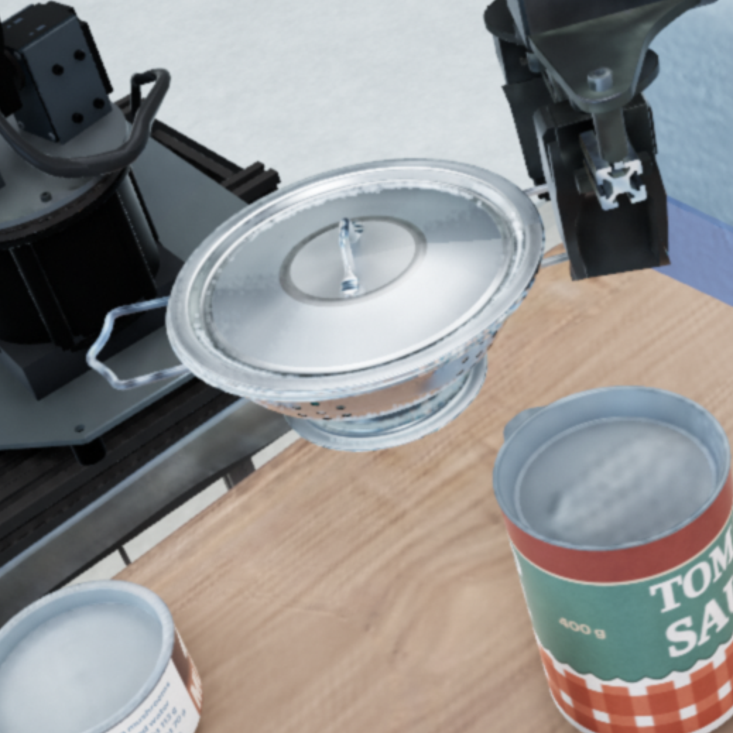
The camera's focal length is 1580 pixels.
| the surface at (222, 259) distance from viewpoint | 43.5 cm |
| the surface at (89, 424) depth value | 66.7 cm |
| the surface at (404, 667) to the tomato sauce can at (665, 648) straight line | 10.3 cm |
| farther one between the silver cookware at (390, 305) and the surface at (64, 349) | the surface at (64, 349) |
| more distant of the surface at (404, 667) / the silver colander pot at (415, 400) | the surface at (404, 667) |
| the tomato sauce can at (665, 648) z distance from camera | 43.2 cm |
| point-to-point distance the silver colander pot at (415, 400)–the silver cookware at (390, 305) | 2.4 cm |
